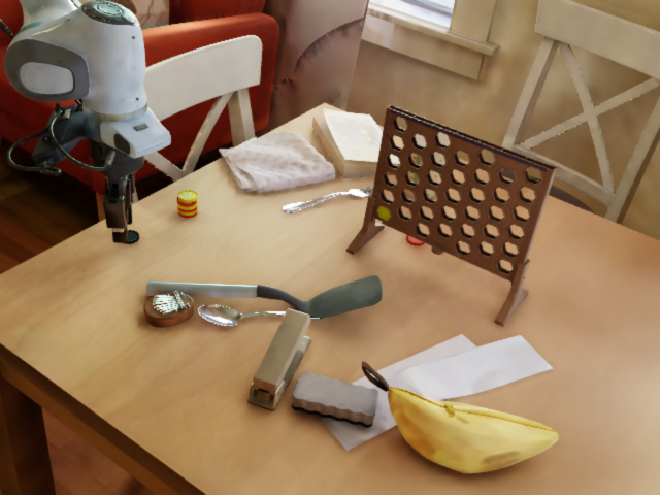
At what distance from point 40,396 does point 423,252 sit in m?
0.623

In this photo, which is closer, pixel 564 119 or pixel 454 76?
pixel 564 119

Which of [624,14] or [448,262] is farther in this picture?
[624,14]

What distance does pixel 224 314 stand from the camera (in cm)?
109.8

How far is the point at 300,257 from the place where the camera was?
4.037 feet

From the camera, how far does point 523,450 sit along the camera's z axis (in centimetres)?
91.0

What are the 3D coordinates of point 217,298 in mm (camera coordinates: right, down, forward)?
(-164, 74, 1129)

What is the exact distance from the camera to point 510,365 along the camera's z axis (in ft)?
3.539

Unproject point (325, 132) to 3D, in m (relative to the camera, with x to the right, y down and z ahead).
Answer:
(-0.009, -0.224, 1.516)

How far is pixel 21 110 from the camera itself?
222.7 cm

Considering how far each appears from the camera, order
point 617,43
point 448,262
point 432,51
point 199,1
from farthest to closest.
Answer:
point 199,1, point 432,51, point 617,43, point 448,262

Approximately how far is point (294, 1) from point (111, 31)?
151.0 cm

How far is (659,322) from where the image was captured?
3.926ft

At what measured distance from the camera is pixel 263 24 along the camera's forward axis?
2.308 m

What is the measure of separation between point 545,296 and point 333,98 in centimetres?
135.7

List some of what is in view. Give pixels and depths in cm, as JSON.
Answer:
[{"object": "brown game board", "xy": [535, 206], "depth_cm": 107.6}, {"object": "paperback book", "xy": [358, 154], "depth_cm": 144.4}, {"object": "yellow pouch", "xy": [470, 438], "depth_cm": 90.3}, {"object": "white chair", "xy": [178, 72], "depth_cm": 140.4}, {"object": "white cloth napkin", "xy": [289, 147], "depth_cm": 144.1}, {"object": "paper strip", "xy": [459, 368], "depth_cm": 106.3}]

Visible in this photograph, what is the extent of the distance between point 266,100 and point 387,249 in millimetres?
1363

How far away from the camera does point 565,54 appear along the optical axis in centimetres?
193.4
